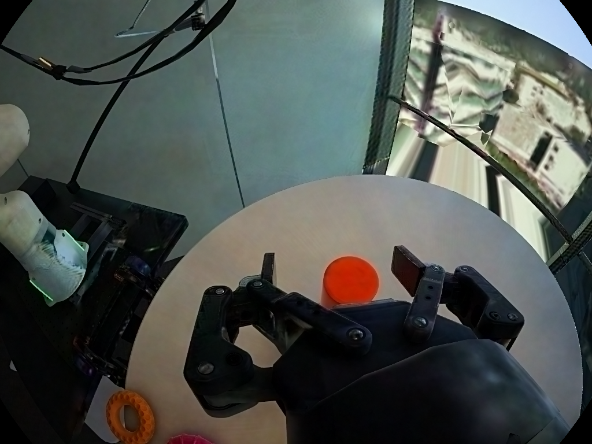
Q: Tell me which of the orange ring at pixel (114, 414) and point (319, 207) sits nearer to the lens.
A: the orange ring at pixel (114, 414)
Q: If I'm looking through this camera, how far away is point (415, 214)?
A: about 46.3cm
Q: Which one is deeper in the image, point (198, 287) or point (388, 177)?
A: point (388, 177)
